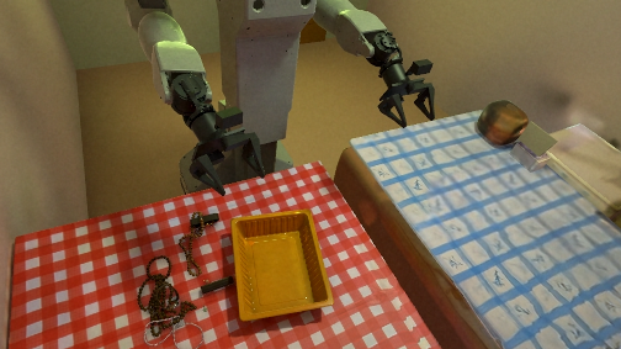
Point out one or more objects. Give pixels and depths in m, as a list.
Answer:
- yellow plastic tray [270, 258]: 0.925 m
- dark cylinder [216, 286]: 0.847 m

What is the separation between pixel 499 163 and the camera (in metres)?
1.67

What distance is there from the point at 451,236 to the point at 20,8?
1.91 meters

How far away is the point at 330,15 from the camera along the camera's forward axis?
41.00 inches

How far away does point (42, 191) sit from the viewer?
47.11 inches

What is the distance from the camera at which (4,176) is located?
0.93 metres

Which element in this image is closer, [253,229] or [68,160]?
[253,229]

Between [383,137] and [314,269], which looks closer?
[314,269]

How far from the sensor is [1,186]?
0.90 m

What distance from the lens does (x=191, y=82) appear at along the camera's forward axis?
0.72 metres

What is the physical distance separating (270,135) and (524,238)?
1018 mm

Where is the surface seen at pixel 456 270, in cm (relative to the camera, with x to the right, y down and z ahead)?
(49.5, 32.6, 125.6)

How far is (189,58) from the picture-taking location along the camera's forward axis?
779 mm

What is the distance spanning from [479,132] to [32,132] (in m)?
1.85

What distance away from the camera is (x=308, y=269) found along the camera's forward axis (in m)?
0.91

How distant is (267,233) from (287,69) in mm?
473

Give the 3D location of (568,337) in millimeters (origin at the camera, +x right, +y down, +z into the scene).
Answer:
(799, 504, 1146)
